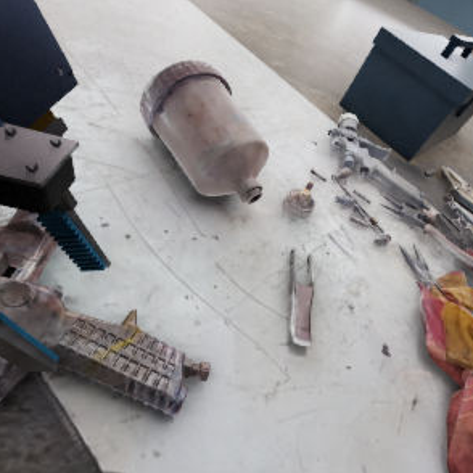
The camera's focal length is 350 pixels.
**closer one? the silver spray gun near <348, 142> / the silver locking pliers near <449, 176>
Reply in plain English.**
The silver spray gun is closest.

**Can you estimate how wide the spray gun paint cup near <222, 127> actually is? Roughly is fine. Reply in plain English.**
I'd put it at 0.08 m.

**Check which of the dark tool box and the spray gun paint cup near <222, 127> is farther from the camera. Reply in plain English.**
I'd go with the dark tool box.

